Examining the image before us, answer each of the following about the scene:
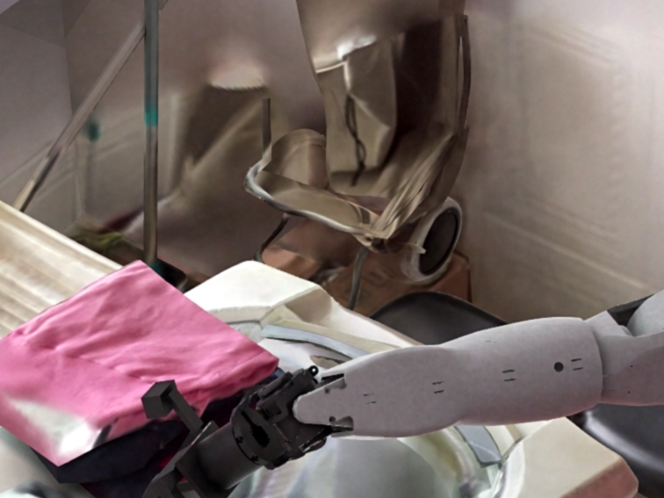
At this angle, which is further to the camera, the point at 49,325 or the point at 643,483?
the point at 643,483

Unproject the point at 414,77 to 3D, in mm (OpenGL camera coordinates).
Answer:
(116, 242, -4090)

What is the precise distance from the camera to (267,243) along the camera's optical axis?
4236 millimetres

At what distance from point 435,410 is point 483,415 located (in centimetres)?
5.9

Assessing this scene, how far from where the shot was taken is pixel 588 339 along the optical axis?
298.6 cm

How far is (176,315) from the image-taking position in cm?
325.8

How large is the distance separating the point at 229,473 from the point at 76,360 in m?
0.30

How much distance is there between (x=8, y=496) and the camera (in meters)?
3.14

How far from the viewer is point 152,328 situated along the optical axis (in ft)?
10.61

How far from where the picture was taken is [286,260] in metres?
4.42

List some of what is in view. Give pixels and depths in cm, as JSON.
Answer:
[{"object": "folded pink garment", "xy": [150, 334], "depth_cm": 322.7}, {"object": "long thin beige bar", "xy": [120, 54], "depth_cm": 435.9}, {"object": "tall brown panel", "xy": [378, 1], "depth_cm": 405.0}]

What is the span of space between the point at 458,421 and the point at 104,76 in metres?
1.55

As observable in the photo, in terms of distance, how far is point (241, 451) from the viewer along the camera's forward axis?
2943 millimetres

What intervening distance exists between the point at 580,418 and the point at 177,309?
2.974ft

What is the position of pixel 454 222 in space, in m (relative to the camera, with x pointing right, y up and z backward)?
(0.185, 0.040, -4.352)

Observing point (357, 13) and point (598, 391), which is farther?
point (357, 13)

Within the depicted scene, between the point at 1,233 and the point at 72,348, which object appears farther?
the point at 1,233

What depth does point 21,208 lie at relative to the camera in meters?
4.35
